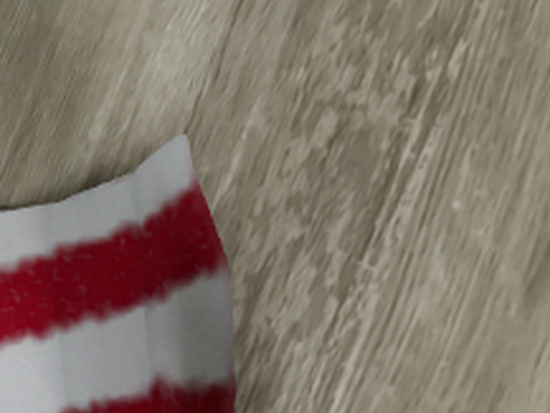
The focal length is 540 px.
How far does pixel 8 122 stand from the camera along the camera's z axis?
0.903 feet

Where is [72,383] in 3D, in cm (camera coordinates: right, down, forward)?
(-10.2, 8.9, 25.0)

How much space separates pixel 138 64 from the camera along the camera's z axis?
0.29 meters

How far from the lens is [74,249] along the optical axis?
0.26 metres

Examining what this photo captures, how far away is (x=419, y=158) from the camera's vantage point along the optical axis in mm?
296

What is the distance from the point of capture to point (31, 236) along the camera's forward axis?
0.856ft

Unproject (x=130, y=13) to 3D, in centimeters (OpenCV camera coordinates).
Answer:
(-7.9, -10.0, 28.9)

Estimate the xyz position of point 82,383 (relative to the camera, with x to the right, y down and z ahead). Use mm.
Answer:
(-96, 88, 248)

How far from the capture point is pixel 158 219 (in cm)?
23.3

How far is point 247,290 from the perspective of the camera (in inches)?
10.94

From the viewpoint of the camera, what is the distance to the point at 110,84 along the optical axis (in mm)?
283

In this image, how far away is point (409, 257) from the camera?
289mm
